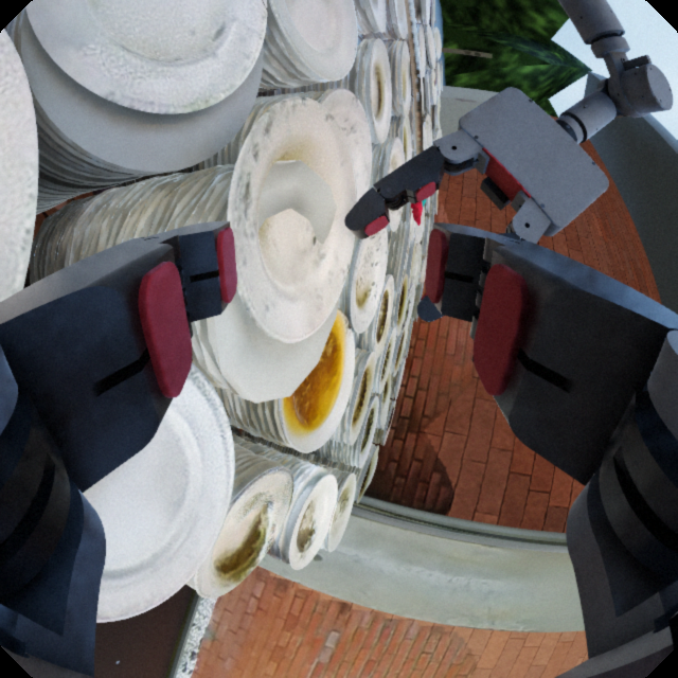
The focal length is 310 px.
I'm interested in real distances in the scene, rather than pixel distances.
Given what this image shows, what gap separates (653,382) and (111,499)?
0.277m

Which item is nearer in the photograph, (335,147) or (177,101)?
(177,101)

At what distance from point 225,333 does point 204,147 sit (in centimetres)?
15.2

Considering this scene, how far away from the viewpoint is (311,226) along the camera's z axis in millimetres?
324

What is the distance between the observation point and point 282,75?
281mm

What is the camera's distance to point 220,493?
0.839 feet

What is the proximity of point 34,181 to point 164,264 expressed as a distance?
120mm

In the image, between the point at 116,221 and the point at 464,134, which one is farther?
the point at 464,134

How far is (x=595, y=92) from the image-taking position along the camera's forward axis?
230 mm

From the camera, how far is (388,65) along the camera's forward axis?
0.510 metres

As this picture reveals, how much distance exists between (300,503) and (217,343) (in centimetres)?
51.6

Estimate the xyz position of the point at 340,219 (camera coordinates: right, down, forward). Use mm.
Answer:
(2, -141, 355)

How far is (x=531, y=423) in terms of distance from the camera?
0.065 m

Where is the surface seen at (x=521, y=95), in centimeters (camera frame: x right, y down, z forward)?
(22.8, -30.4, 26.3)

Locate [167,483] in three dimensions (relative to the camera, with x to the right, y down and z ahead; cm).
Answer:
(-14.4, 12.1, 21.8)

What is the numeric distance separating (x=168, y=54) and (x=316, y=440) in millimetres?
530

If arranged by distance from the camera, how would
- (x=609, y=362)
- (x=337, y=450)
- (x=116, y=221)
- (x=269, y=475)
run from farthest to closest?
1. (x=337, y=450)
2. (x=269, y=475)
3. (x=116, y=221)
4. (x=609, y=362)

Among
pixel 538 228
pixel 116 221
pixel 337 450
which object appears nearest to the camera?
pixel 116 221

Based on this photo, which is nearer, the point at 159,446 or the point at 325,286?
the point at 159,446

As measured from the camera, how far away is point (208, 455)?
24.6cm

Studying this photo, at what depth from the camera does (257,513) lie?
1.411 ft

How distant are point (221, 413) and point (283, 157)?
0.229 metres

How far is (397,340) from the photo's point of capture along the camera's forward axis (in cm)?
124.3
